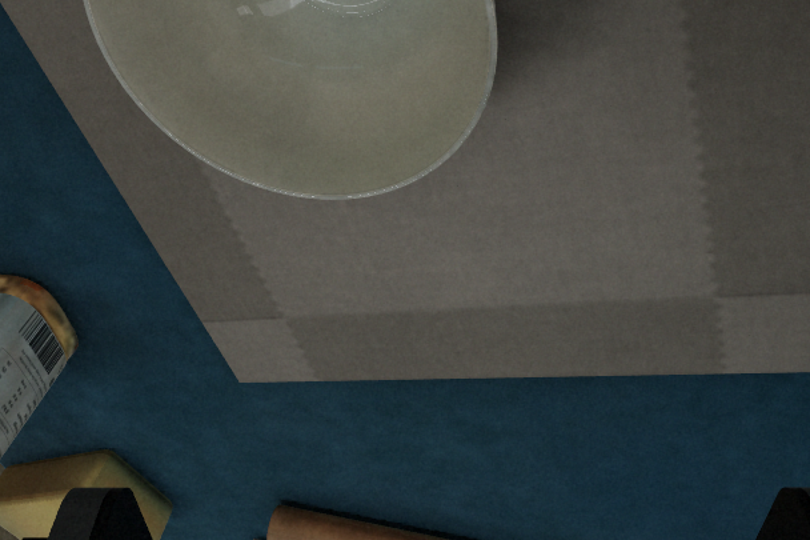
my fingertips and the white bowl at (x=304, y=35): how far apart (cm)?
19.3
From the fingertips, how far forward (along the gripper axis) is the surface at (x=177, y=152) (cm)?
20.8
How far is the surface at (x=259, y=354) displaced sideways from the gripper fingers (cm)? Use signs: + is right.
-9.2
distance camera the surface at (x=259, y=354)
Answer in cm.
41.4
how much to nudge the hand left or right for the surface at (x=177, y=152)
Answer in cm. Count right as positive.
-11.0
